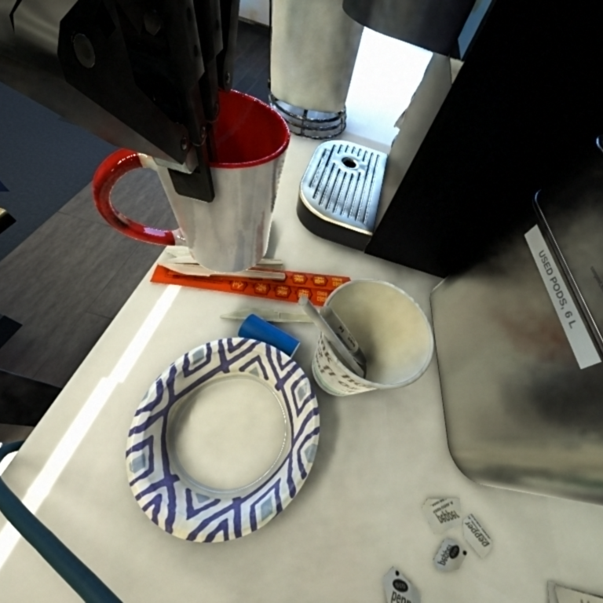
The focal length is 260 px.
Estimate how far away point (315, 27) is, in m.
0.380
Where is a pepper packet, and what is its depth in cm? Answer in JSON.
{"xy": [454, 552], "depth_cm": 22.5}
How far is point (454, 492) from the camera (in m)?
0.251
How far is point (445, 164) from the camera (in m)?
0.255
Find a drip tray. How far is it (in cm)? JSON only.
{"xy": [330, 182], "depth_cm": 38.5}
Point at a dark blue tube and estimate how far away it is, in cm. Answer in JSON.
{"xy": [89, 593], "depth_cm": 13.7}
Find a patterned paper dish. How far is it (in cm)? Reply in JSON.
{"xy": [201, 447], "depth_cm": 23.3}
